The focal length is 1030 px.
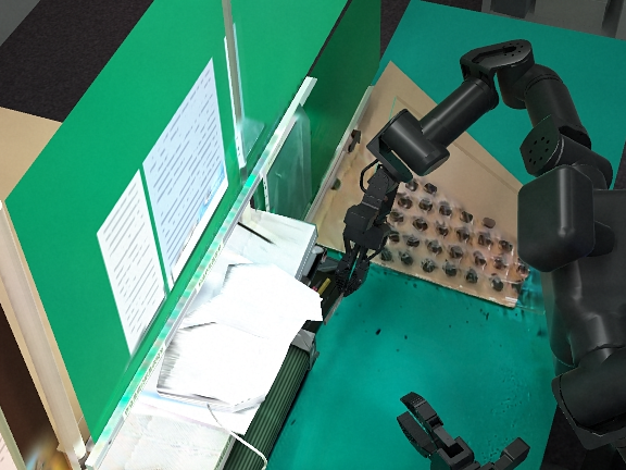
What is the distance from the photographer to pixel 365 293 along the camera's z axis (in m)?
2.266

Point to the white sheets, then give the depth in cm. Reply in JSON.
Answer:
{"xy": [254, 287], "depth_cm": 180.0}

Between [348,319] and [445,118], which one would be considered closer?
[445,118]

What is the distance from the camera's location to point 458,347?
2.168 metres

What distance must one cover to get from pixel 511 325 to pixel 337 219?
47.3cm

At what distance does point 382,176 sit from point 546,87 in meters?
0.350

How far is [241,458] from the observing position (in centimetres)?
191.2

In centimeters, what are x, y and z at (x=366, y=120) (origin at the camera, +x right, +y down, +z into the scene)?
(13.6, -29.0, 262.0)

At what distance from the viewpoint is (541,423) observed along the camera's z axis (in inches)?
80.58

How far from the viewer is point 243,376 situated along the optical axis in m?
1.667

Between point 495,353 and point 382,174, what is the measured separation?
46.2cm

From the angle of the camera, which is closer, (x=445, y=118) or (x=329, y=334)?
(x=445, y=118)

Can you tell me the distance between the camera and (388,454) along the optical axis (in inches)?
79.09

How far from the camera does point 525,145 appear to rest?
1871 millimetres

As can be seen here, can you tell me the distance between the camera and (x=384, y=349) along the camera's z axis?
216.8 cm

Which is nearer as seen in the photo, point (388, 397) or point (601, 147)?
point (388, 397)

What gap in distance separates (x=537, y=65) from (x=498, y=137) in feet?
1.794

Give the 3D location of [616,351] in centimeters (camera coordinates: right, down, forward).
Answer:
(44.6, 17.2, 153.8)
